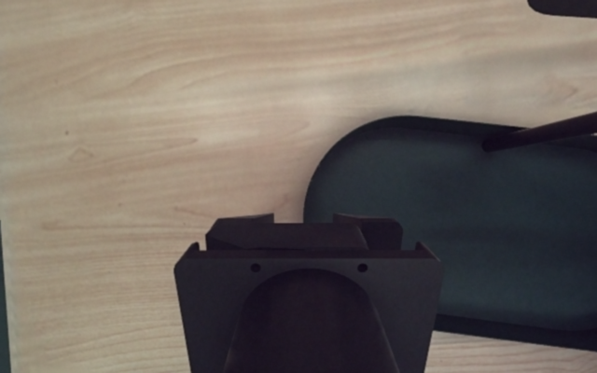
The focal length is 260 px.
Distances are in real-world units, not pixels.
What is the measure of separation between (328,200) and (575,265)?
210 mm

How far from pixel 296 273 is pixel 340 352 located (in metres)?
0.033

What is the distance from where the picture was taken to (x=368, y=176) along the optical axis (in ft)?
0.720

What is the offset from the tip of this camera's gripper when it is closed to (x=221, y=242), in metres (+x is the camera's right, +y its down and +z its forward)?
(-0.037, -0.003, -0.091)

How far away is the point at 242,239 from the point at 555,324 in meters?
0.271

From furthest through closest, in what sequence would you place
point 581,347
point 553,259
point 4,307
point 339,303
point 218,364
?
point 4,307 > point 553,259 > point 581,347 > point 218,364 > point 339,303

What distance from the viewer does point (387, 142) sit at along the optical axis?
0.220 metres

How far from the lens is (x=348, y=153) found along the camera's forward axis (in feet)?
0.724

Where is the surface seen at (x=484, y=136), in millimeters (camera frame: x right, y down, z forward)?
(156, -42, 217)

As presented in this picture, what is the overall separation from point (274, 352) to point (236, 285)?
3.8cm

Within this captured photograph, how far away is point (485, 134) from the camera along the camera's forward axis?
21.3 centimetres

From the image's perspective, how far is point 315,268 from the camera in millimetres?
97

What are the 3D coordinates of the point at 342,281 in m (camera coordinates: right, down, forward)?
(0.016, 0.034, 0.094)

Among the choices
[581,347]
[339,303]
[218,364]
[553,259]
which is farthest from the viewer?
[553,259]

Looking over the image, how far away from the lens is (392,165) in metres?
0.220

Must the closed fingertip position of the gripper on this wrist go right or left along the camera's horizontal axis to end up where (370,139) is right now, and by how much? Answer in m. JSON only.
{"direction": "right", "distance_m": 0.058}

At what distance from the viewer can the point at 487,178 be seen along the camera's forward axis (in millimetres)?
218

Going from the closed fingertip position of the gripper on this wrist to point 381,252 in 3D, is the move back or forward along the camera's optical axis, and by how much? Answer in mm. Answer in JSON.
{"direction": "back", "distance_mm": 103}

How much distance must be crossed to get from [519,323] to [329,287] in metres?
0.226

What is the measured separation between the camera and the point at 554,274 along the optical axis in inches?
8.42

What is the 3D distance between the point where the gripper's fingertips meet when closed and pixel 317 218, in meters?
0.020

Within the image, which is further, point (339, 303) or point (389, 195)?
point (389, 195)

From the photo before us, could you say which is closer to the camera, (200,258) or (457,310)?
(200,258)

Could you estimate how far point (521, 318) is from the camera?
0.213m

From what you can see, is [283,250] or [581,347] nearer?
[283,250]

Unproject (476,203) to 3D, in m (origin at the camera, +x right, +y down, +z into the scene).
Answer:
(0.149, 0.014, 0.217)
